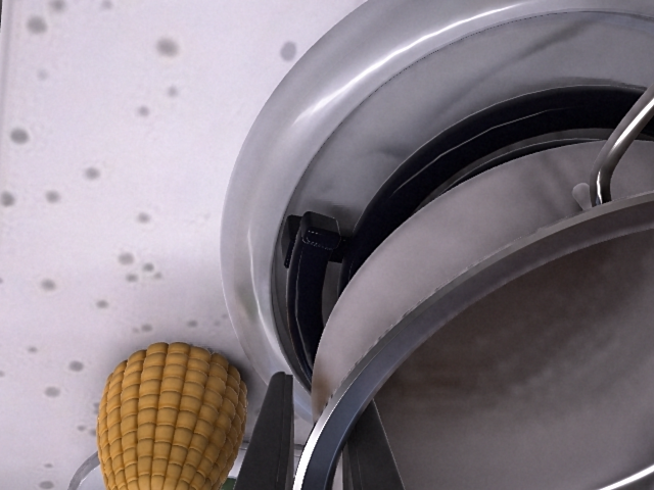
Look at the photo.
The remaining forward travel before the fingers are even with the yellow corn near (181, 424) is 31 millimetres.
The side offset from the fingertips to the yellow corn near (181, 424) works out to 29 millimetres to the left.
